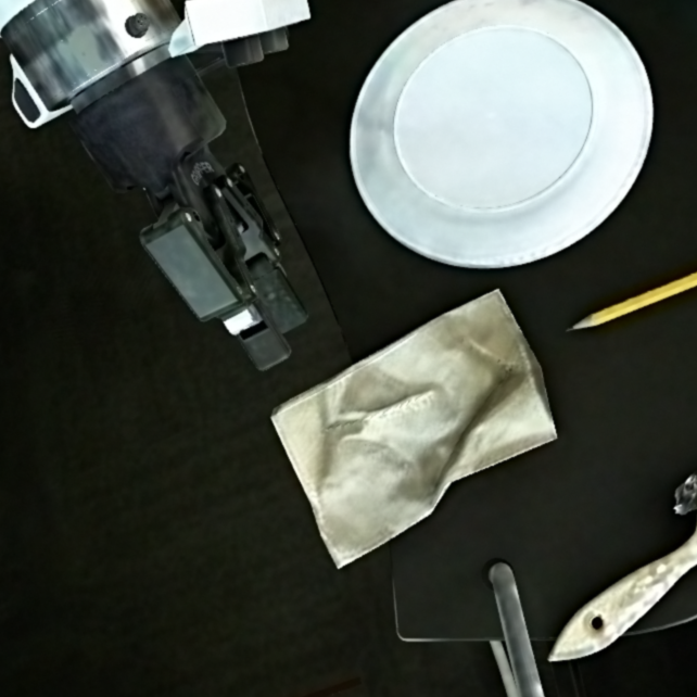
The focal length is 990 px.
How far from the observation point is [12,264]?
157.2 centimetres

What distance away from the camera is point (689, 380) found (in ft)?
1.823

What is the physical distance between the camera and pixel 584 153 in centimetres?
59.4

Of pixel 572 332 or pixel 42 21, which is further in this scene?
pixel 572 332

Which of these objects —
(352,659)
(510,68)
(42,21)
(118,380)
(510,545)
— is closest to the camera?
(42,21)

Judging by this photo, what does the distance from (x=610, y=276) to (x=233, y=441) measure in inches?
34.58

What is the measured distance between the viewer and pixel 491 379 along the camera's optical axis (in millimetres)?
585

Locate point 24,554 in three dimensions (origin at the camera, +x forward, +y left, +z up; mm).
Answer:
(1440, 472, -299)

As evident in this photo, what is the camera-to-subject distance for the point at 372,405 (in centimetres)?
60.0

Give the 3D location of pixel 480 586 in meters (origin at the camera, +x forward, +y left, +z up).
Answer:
(0.563, -0.075, -0.135)

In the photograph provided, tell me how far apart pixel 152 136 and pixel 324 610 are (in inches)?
35.41

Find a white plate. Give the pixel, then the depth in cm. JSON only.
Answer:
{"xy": [556, 139], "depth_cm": 60.1}

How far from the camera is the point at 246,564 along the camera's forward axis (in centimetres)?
133.6

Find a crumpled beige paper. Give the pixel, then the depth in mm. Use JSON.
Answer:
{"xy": [431, 433], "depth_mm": 585}

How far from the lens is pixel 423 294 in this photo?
2.017 feet

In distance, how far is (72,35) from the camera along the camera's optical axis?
1.618 feet

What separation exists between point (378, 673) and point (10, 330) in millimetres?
772

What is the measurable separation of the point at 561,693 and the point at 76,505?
2.402 feet

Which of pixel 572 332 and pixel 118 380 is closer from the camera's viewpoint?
pixel 572 332

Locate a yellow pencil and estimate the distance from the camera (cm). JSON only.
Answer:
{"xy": [649, 300], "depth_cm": 56.5}
